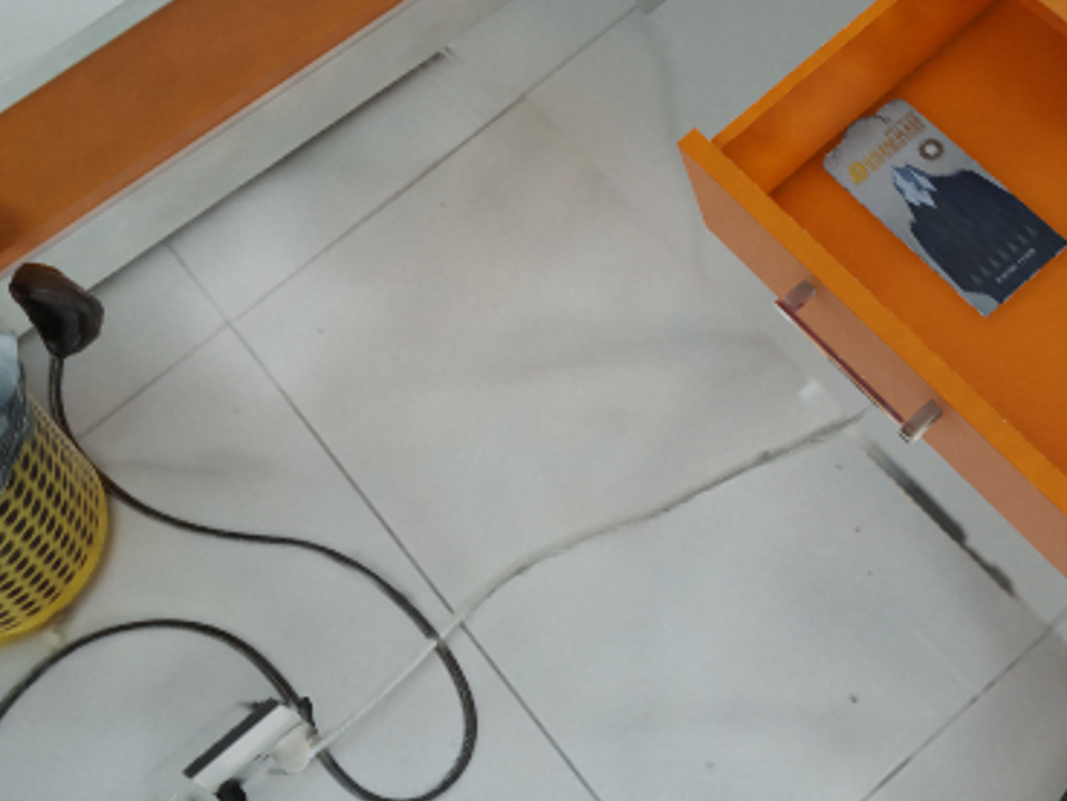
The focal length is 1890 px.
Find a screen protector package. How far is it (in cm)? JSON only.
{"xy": [987, 244], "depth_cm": 122.2}
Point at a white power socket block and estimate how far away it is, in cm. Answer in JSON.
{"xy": [250, 759], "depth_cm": 173.6}
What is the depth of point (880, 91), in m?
1.28
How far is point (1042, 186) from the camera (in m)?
1.24
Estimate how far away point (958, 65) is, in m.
1.29
